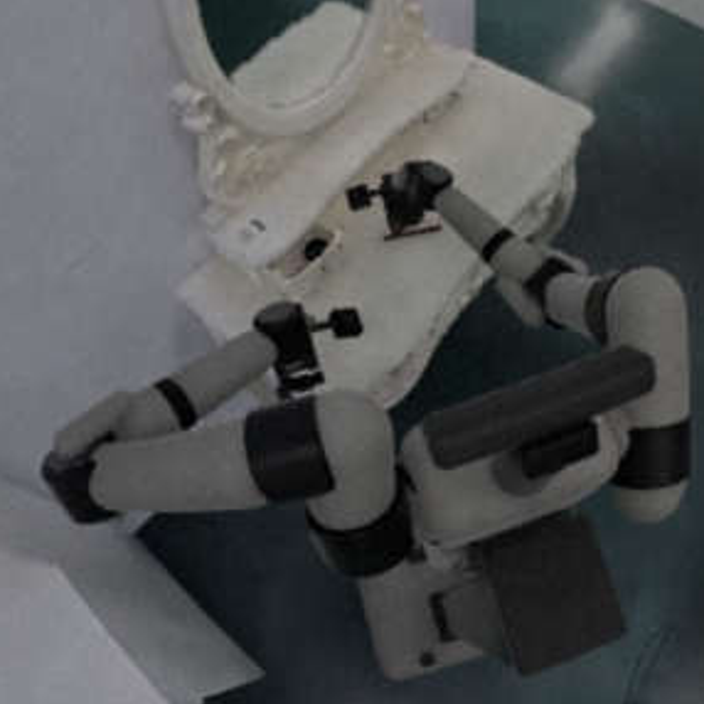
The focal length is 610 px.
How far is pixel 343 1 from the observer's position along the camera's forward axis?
1.068 meters

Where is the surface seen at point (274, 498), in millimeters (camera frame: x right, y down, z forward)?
(-61, 120, 485)

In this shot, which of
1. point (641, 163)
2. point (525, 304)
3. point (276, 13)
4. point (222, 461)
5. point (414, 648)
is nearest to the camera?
point (222, 461)

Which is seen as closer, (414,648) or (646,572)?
(414,648)

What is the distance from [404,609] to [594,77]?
7.528 feet

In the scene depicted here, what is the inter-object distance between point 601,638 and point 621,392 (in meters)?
0.252

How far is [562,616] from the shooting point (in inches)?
19.87

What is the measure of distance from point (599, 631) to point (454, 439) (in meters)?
0.274

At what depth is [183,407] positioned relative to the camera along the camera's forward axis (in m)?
0.627

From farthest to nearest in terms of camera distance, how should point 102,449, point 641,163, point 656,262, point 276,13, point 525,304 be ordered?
point 641,163 → point 656,262 → point 276,13 → point 525,304 → point 102,449

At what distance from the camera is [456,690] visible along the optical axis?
1.521 metres

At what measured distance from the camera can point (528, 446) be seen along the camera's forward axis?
40.6cm

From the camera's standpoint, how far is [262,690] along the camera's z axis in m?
1.562

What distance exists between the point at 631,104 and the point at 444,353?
4.777 ft

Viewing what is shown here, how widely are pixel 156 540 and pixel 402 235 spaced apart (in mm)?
1214

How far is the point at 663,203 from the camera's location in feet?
6.887

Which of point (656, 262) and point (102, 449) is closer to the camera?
point (102, 449)

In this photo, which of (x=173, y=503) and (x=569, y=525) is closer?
(x=173, y=503)

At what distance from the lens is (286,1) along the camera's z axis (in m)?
0.956

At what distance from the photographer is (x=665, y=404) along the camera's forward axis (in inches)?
20.89

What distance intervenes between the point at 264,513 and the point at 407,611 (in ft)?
1.802

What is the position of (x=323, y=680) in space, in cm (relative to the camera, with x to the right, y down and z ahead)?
(-5.8, 93.6, 156.5)

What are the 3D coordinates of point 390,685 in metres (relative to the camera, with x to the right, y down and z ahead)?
(0.126, 0.938, 1.545)
